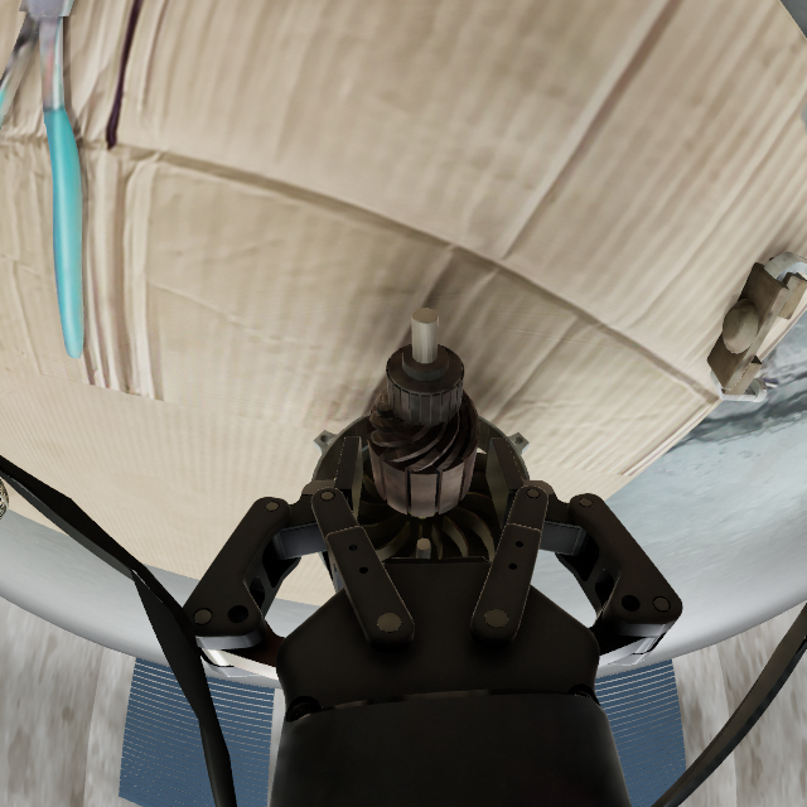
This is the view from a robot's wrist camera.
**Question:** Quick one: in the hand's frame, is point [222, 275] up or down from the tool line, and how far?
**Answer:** up 0.080 m

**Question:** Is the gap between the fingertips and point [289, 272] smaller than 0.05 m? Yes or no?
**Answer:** no

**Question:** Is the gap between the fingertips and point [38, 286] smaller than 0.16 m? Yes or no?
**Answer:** no

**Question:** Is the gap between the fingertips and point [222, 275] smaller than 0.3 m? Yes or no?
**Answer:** yes

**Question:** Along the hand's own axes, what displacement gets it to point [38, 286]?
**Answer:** left 0.208 m / up 0.091 m / forward 0.009 m

